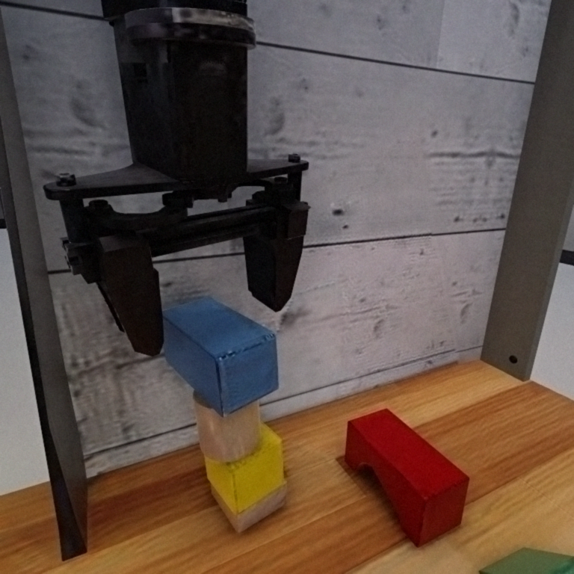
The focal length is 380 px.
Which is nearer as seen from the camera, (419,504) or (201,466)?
(419,504)

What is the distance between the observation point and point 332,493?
0.20 m

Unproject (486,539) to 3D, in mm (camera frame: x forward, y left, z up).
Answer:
(181, -96, -121)

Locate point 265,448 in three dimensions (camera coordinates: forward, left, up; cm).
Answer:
(17.6, 1.0, -7.5)

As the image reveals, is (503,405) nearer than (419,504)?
No

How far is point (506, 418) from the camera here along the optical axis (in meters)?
0.27

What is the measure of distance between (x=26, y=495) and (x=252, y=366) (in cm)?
15.5

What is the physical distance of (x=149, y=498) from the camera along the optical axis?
0.20 m

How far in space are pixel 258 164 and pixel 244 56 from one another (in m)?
0.04

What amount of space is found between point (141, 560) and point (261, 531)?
55mm

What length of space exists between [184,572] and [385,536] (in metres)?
0.09

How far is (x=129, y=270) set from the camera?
124 mm

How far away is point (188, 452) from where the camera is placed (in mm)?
232

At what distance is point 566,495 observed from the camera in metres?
0.21

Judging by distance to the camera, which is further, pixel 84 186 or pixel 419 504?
pixel 419 504

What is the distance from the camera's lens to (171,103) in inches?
4.49

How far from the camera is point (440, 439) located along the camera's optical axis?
24.6cm
